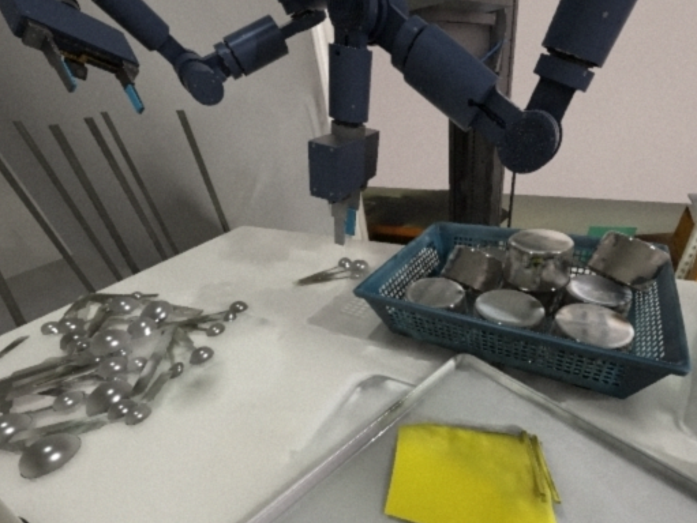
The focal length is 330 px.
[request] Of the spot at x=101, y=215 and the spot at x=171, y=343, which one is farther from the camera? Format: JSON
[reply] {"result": "spot at x=101, y=215"}
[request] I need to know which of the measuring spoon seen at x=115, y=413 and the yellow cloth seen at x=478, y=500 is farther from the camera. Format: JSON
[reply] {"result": "measuring spoon"}
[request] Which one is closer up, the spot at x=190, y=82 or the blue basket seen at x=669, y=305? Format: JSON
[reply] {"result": "blue basket seen at x=669, y=305"}
